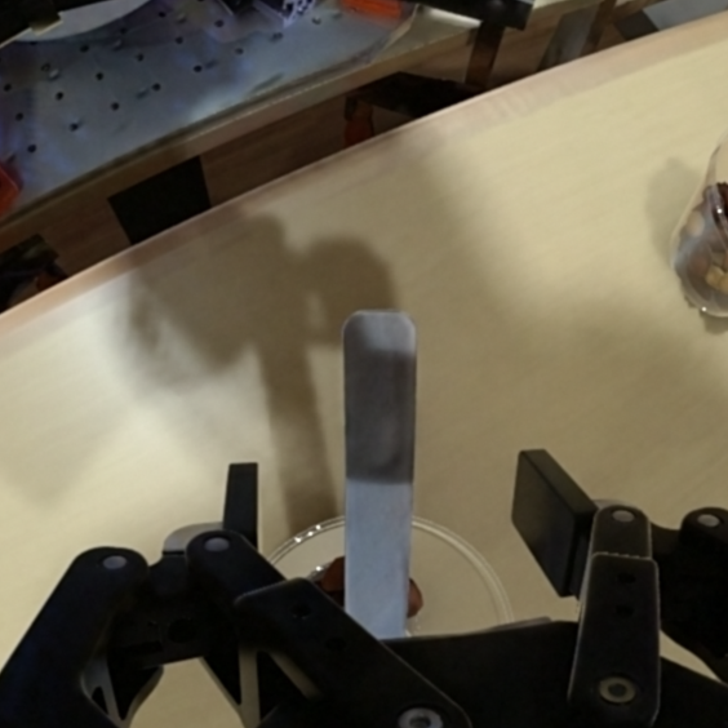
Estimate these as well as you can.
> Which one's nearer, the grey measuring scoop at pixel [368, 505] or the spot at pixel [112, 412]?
grey measuring scoop at pixel [368, 505]
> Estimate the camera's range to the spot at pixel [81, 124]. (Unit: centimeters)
31.1
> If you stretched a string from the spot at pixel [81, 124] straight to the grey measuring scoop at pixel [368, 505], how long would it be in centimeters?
25.7
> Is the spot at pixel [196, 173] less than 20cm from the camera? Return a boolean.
false
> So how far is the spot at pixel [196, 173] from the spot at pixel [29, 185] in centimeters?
27.8
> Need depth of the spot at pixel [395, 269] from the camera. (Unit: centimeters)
28.5
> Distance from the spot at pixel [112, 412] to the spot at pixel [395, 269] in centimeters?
13.4
